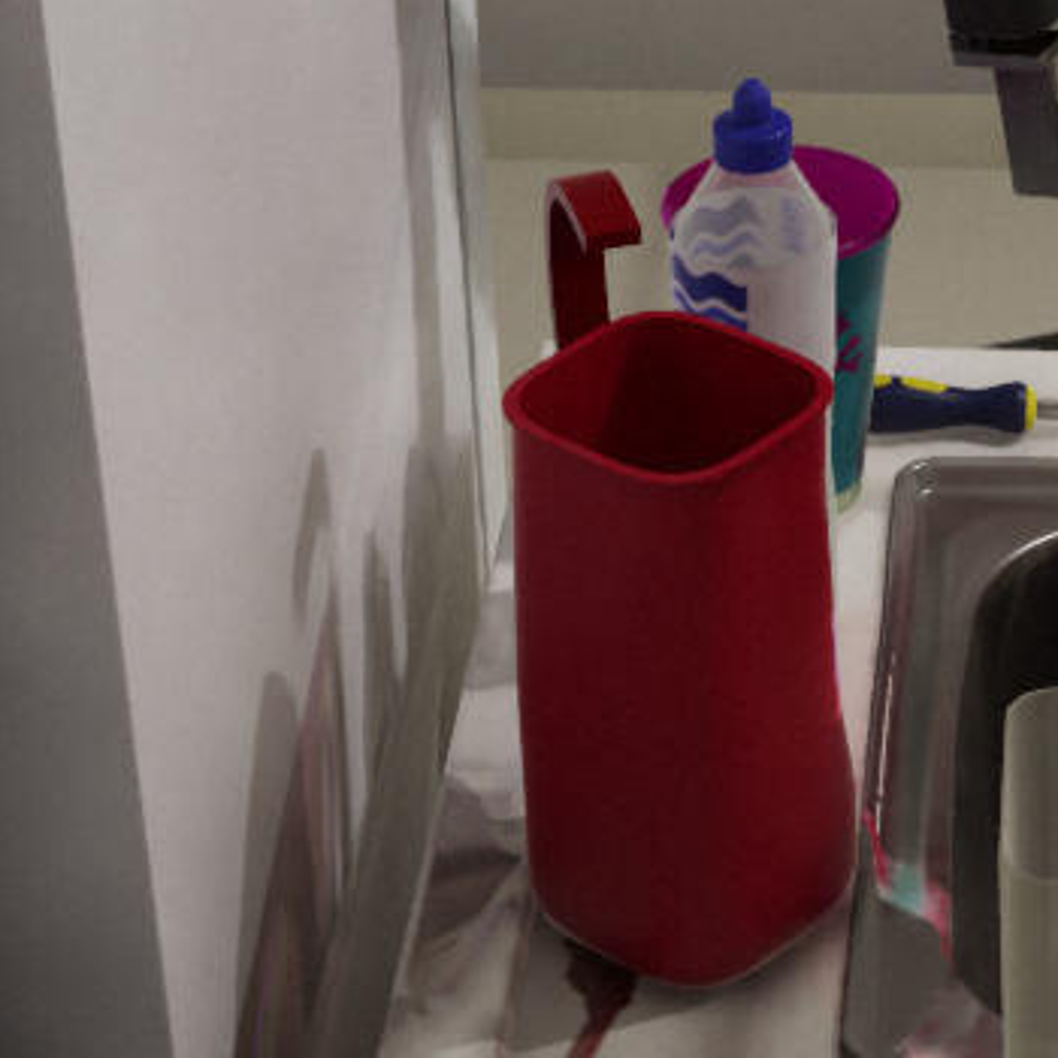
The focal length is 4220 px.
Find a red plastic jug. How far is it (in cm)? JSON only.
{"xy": [630, 639], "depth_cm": 141.4}
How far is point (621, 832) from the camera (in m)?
1.461
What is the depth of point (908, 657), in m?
1.666
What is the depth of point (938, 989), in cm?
149.1
